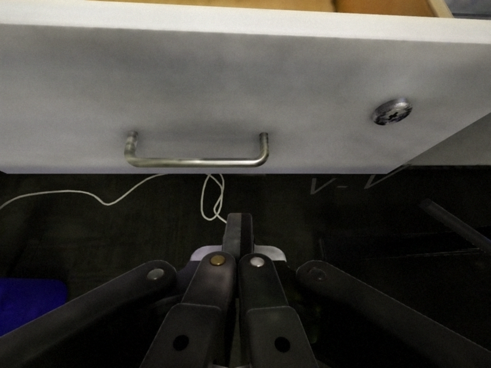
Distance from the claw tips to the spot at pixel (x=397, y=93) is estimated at 12.8 centimetres.
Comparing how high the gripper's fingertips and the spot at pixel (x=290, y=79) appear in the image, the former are lower.
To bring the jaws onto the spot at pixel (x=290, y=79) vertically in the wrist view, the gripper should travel 8.0 centimetres up.
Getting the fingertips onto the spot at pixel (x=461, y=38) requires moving 10.8 centimetres right, 9.6 centimetres up and 1.5 centimetres forward.
